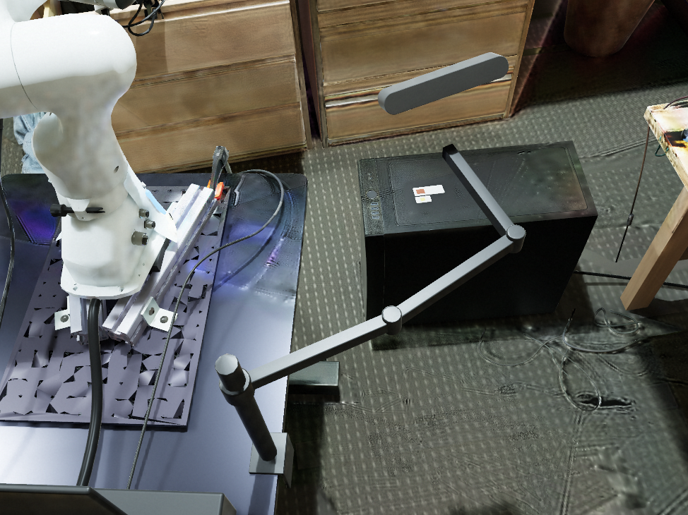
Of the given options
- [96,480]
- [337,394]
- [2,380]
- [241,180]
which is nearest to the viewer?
[96,480]

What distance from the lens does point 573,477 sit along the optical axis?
5.399ft

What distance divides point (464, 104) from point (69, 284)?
155.5 cm

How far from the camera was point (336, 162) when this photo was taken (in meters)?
2.256

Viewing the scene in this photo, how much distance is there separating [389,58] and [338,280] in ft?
2.268

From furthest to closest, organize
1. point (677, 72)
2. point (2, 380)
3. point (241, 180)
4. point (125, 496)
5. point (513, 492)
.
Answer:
point (677, 72), point (513, 492), point (241, 180), point (2, 380), point (125, 496)

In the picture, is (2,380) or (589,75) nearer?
(2,380)

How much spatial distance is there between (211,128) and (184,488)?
1.417 metres

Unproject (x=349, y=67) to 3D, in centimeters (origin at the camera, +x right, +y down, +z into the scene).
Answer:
(1.6, -57.9, 202.3)

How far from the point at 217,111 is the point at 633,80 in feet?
4.890

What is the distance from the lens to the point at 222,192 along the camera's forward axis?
4.017 feet

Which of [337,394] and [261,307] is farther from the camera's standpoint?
[337,394]

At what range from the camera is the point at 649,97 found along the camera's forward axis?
2347 mm

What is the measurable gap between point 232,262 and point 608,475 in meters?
1.112

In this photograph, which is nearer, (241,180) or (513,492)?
(241,180)

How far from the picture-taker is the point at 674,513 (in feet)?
5.214

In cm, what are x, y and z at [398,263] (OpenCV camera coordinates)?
(13.3, 1.5, 162.5)

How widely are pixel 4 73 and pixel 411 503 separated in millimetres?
1310

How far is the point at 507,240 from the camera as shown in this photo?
838 mm

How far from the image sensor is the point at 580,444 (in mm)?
1690

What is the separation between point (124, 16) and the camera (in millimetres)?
1585

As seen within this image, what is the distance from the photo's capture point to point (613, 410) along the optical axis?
173.3cm

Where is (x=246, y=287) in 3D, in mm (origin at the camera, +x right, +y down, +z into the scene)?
(-165, 50, 1119)
